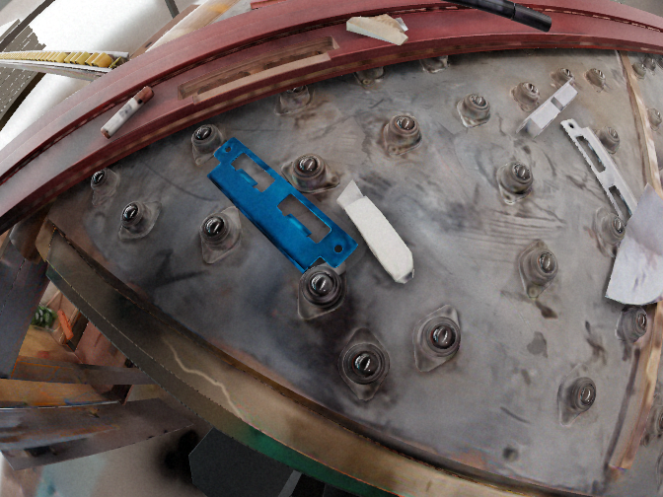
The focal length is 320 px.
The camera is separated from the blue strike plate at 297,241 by 21.9 cm.
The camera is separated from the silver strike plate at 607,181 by 22.3 cm.
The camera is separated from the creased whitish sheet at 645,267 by 18.3 cm.
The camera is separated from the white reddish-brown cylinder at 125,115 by 22.1 cm.
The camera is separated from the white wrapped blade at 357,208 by 22.4 cm.
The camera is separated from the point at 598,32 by 26.5 cm.
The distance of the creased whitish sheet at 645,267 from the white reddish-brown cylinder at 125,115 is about 46.0 cm.
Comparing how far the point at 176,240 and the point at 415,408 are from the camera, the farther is the point at 176,240.
